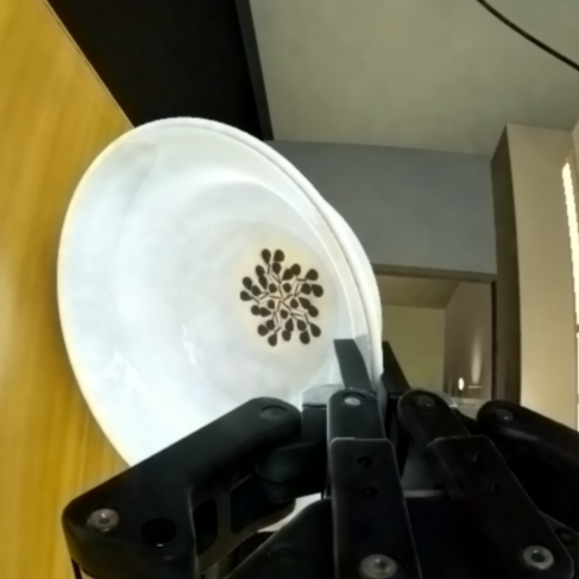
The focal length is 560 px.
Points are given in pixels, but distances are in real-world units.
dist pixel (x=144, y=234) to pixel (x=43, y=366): 7.8 centimetres.
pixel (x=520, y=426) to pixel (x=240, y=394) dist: 14.8 centimetres.
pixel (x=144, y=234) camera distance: 22.3 centimetres.
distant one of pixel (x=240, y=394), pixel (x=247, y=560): Pixel (x=240, y=394).
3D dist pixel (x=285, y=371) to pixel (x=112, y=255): 8.9 centimetres.
